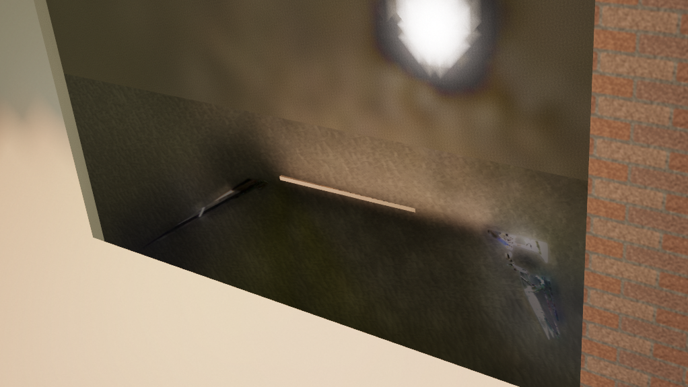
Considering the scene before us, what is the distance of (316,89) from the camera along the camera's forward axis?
3.661 meters

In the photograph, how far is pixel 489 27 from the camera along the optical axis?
307.3 centimetres

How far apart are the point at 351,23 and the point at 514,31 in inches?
26.59

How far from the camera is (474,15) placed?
308.4 centimetres

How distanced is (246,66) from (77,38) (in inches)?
43.42

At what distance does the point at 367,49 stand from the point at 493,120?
1.833 ft

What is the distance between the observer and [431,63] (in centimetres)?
327.5

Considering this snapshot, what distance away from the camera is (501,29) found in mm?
3050

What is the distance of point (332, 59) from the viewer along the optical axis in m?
3.542

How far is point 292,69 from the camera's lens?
3.690 m

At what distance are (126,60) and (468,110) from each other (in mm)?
1829

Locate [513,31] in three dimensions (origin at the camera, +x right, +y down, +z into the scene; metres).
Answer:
(0.567, -0.541, 3.023)

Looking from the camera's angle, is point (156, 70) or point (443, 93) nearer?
point (443, 93)

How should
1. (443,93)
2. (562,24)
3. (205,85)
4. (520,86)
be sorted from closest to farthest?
(562,24) → (520,86) → (443,93) → (205,85)

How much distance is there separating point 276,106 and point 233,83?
0.783 ft

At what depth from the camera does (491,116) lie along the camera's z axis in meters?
3.222

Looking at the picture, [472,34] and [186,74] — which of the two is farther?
[186,74]

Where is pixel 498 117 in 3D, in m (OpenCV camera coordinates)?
(0.546, -0.269, 3.204)

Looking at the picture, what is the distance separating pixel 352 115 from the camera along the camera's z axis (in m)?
3.605

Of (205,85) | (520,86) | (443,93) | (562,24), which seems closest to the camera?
(562,24)

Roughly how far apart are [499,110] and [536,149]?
186 mm

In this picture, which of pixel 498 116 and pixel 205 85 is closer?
pixel 498 116

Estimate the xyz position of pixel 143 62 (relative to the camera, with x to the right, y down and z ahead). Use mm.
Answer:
(-934, -609, 4227)
